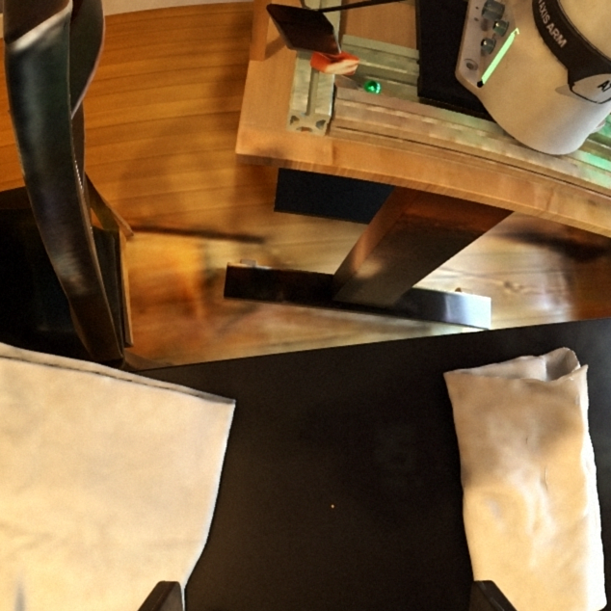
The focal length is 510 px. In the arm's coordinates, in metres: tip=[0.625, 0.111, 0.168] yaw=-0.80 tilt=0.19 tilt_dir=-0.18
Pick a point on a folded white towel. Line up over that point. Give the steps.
Folded white towel: pixel (531, 560)
Going straight down, the gripper lands at: (267, 488)
Gap right in the picture ≈ 0.215 m
Gap up in the picture ≈ -0.065 m
Picture right, in the arm's axes = (cos(yaw), sin(yaw)) = (cos(-0.80), sin(-0.80)) = (0.697, -0.717)
Picture up, in the arm's axes = (-sin(yaw), cos(yaw)) = (0.717, 0.697)
Move = gap right × picture right + gap up × picture up = 0.215 × (0.697, -0.717) + (-0.065) × (0.717, 0.697) = (0.103, -0.199) m
Target = tip + move = (0.625, 0.111) + (0.103, -0.199) = (0.728, -0.088) m
Distance to move = √(0.103² + (-0.199)²) = 0.224 m
Lined up before moving (within 0.02 m)? 0.224 ≥ 0.02, so no
